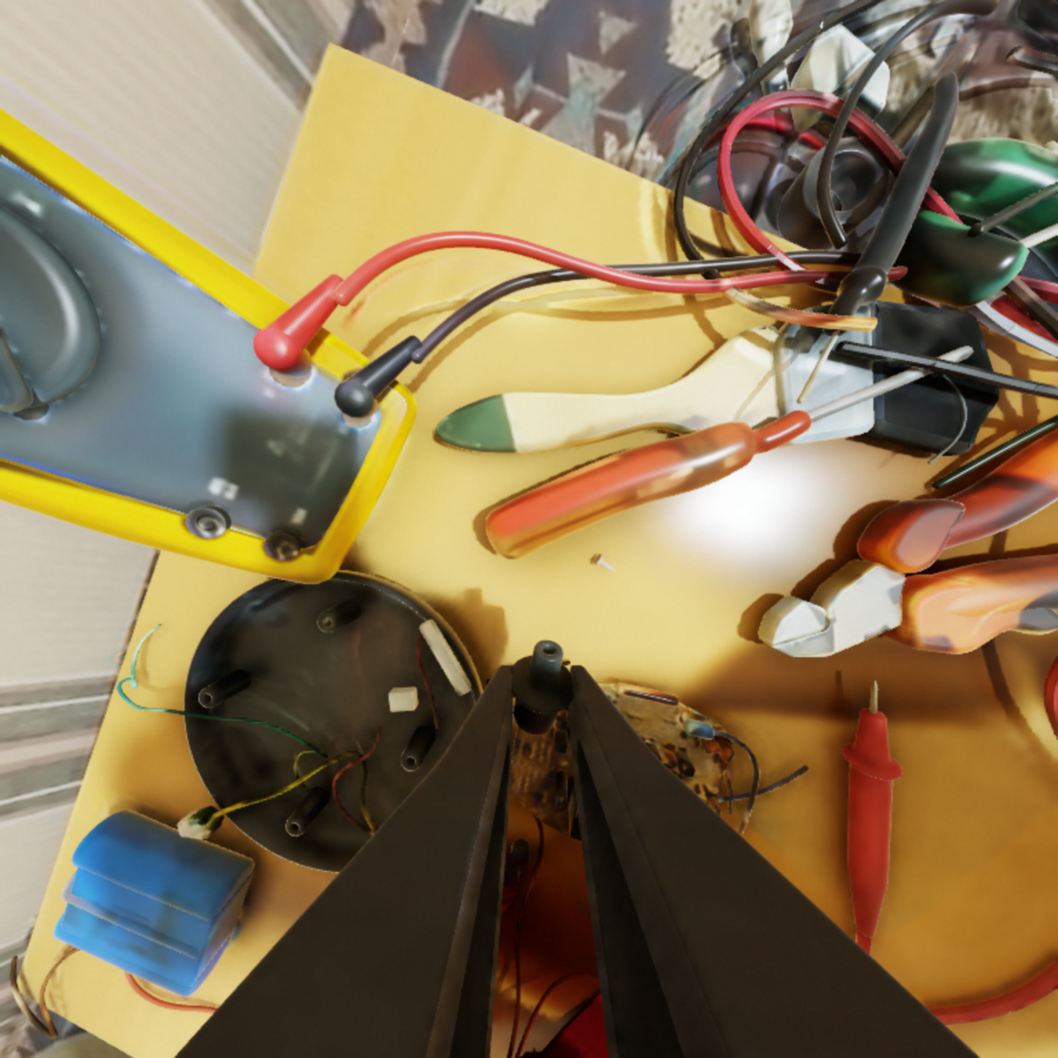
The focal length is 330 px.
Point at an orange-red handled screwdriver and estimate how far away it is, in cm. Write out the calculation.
Location: (649, 481)
Opposite edges: (487, 537), (918, 369)
Span in pixels = sqrt((918 - 487)^2 + (537 - 369)^2) = 463 px
Actual span: about 14.0 cm
Distance = focal length * actual span / span in pixels = 330 * 14.0 / 463 = 10.0 cm
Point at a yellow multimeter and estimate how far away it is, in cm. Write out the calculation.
Location: (167, 371)
Opposite edges: (79, 526), (214, 253)
Span in pixels = sqrt((214 - 79)^2 + (526 - 253)^2) = 305 px
Actual span: about 7.4 cm
Distance = focal length * actual span / span in pixels = 330 * 7.4 / 305 = 8.0 cm
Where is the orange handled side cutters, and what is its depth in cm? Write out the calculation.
Location: (867, 593)
Opposite edges: (894, 504), (963, 652)
Span in pixels = sqrt((963 - 894)^2 + (652 - 504)^2) = 163 px
Actual span: about 5.0 cm
Distance = focal length * actual span / span in pixels = 330 * 5.0 / 163 = 10.1 cm
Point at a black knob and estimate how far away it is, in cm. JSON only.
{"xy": [536, 688], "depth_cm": 7.3}
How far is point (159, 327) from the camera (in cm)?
7.8
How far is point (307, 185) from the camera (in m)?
0.121
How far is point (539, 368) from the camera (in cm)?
12.0
